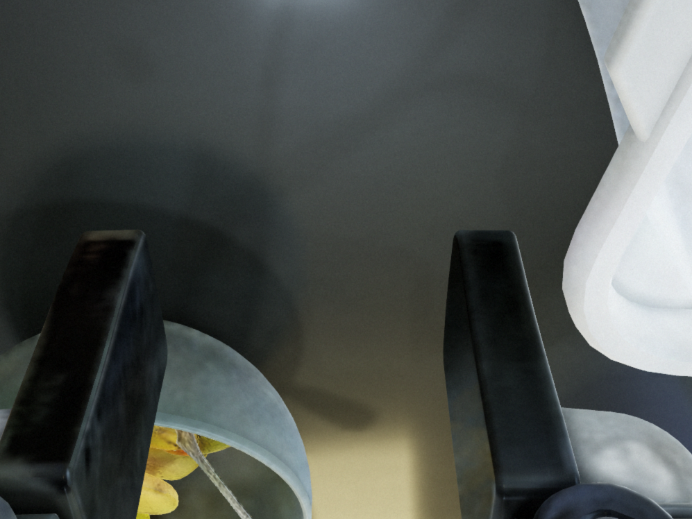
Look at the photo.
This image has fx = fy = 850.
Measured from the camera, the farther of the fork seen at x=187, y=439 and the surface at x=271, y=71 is the fork seen at x=187, y=439.
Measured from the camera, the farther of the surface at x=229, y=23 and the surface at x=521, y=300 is the surface at x=229, y=23.
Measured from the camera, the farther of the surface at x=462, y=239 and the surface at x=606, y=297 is the surface at x=606, y=297.
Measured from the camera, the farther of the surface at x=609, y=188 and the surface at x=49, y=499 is the surface at x=609, y=188.
